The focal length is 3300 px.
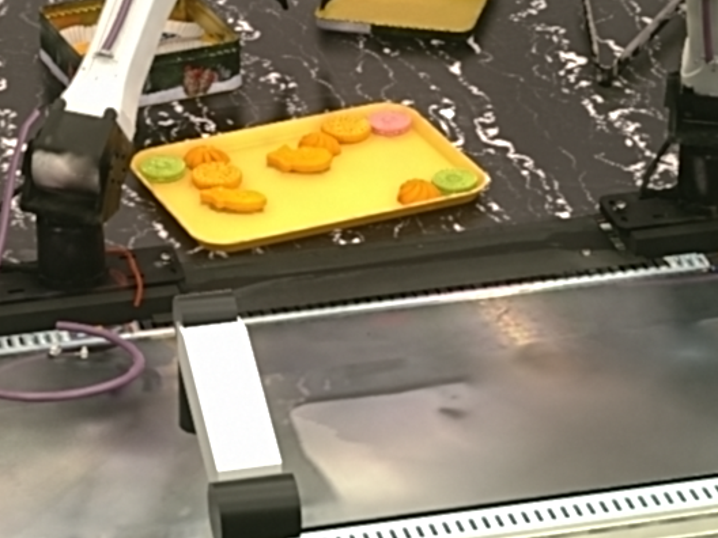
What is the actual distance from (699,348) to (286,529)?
78.8cm

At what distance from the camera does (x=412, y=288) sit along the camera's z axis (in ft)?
9.910

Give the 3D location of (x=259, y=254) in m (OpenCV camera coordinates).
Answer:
(-0.094, -0.013, 3.089)

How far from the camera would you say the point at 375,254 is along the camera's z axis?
3.089 m

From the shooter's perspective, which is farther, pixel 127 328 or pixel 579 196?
pixel 579 196

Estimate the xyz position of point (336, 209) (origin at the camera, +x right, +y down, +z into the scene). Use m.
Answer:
(-0.022, -0.057, 3.171)

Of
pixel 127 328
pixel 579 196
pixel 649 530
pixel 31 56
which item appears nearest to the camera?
pixel 649 530

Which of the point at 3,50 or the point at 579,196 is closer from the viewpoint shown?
the point at 579,196

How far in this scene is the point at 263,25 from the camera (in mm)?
3571

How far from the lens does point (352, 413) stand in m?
2.827

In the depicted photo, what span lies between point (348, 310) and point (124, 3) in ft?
1.134

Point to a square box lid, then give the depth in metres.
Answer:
(370,11), 3.601 metres

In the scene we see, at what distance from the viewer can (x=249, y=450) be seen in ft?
7.387

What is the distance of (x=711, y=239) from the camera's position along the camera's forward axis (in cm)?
308.9

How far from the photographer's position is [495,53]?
3502 mm

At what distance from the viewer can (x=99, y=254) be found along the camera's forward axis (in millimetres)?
2975

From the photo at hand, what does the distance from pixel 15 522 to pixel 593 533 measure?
0.467 meters

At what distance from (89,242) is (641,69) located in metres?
0.762
